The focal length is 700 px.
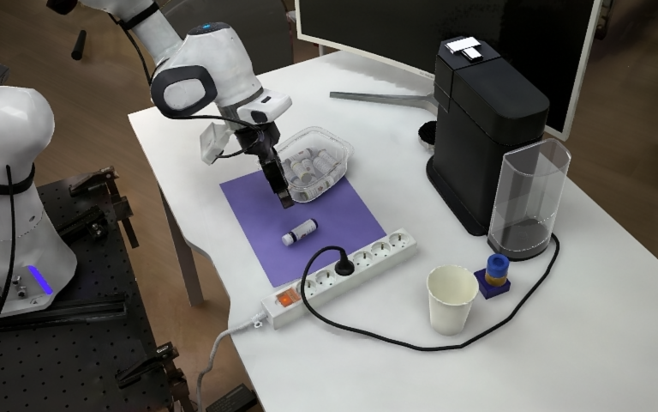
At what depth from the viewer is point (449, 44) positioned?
1.365 meters

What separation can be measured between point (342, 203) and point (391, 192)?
0.110m

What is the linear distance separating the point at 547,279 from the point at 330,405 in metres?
0.485

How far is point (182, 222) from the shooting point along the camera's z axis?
147.6 cm

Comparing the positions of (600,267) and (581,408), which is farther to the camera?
(600,267)

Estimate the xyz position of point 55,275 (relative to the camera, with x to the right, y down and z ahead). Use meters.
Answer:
(-0.482, 0.122, 1.242)

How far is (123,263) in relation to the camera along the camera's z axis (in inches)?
53.17

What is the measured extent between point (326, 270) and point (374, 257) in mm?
97

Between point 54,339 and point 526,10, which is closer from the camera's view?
point 54,339

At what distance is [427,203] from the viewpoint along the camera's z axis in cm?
148.9

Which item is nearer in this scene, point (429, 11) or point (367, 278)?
point (367, 278)

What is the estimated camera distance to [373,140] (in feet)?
5.391

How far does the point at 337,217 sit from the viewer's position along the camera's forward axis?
1.468 metres

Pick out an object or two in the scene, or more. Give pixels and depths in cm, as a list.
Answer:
- white paper cup [449,302]: 128.0 cm
- black coffee machine [478,119]: 129.1 cm
- white power strip [331,287]: 129.0 cm

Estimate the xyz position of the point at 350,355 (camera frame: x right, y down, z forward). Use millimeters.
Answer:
(38, 261, 1231)

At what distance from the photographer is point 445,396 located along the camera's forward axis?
116.9cm

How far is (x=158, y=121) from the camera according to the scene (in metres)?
1.725

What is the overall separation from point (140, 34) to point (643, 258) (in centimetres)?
103.1
